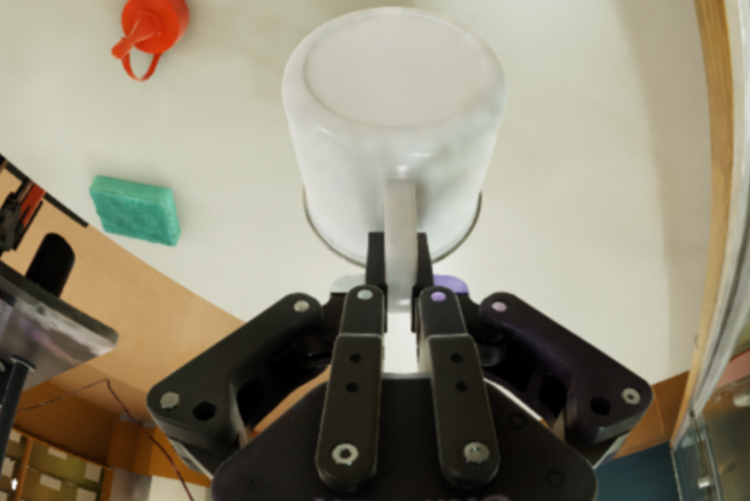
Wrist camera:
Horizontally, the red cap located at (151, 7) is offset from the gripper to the left.
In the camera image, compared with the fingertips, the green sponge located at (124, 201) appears higher.
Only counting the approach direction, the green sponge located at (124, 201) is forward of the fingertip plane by 5.3 inches.
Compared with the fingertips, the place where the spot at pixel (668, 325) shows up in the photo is lower.
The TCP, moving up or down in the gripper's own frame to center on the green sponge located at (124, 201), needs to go 1.5 inches down.
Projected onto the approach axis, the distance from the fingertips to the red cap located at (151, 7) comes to 3.2 inches.
